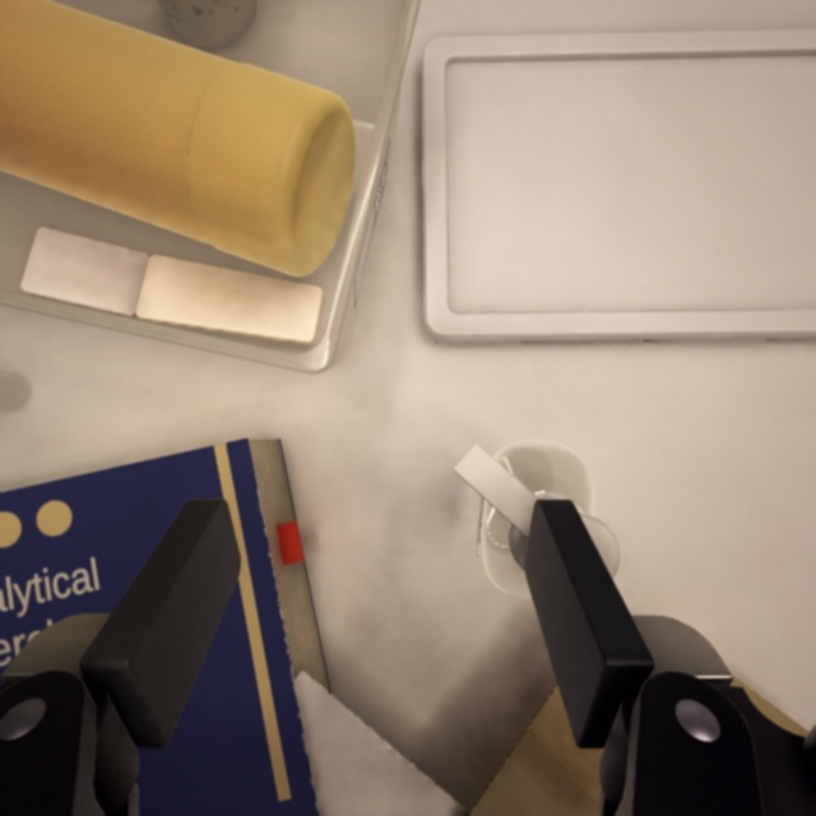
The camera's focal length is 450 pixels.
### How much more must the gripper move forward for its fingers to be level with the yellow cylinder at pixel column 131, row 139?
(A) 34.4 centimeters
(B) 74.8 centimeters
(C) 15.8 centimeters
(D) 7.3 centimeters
C

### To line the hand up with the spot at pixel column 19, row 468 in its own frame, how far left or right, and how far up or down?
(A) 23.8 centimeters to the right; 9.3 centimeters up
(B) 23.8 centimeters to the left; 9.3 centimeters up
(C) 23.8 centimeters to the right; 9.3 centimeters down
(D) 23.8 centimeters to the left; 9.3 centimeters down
D

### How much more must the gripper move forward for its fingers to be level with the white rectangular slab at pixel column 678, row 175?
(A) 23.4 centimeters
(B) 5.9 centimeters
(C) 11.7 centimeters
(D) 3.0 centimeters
A

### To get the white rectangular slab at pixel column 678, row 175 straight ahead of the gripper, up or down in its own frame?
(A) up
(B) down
A

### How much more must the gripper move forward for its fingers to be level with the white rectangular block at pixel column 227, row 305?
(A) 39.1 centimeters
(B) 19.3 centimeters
B

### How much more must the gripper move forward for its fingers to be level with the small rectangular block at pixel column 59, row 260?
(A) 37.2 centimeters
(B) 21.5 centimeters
B

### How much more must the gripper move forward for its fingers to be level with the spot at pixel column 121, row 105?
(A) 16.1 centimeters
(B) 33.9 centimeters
A

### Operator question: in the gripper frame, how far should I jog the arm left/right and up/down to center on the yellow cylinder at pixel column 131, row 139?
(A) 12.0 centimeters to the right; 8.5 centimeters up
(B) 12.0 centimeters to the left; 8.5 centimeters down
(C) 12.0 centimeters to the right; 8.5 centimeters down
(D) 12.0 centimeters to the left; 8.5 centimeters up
D

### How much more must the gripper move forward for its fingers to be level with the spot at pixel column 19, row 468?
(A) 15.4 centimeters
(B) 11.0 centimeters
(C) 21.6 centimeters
A

